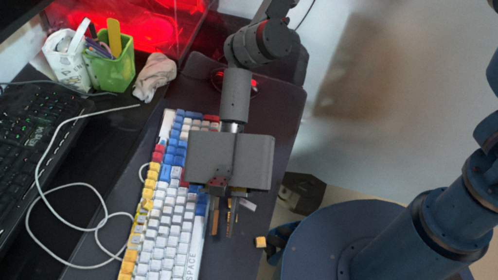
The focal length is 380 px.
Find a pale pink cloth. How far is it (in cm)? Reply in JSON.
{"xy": [158, 62], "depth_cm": 83.8}
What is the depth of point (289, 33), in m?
0.57
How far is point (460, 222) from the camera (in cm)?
68.4
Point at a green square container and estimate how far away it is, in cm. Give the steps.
Position in the image: (99, 76)
Edges: (89, 74), (134, 58)
Span in the image = sqrt((134 - 89)**2 + (74 - 58)**2) = 48 px
Real span ~ 10.0 cm
Distance from the camera = focal length * real span / span in the image = 380 * 10.0 / 48 = 79.2 cm
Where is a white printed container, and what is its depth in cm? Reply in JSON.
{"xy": [59, 44], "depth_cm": 76.5}
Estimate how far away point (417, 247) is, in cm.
75.9
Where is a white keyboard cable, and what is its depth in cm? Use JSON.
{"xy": [96, 236], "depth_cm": 62.0}
